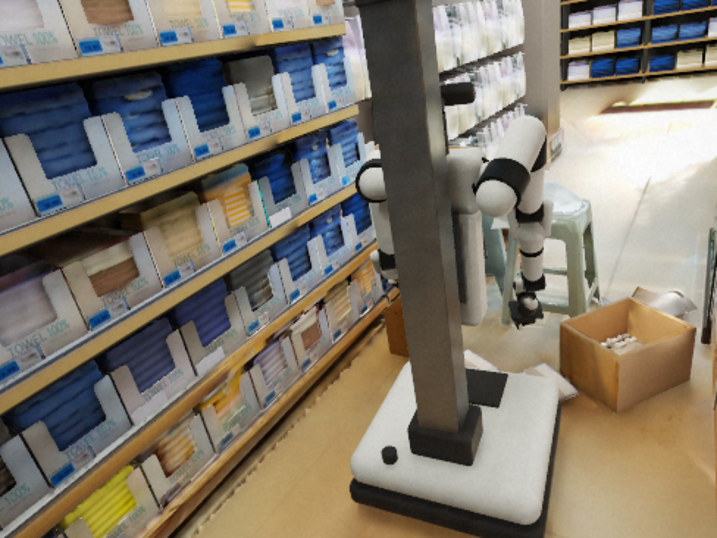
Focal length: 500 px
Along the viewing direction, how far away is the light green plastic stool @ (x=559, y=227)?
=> around 6.0 feet
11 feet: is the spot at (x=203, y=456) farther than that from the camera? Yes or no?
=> no
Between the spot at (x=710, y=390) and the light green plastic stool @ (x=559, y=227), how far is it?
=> around 2.3 feet
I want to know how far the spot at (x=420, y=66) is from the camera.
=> around 2.8 feet
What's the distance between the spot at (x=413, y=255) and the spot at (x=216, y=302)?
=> around 2.2 feet
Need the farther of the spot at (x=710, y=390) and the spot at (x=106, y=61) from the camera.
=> the spot at (x=710, y=390)
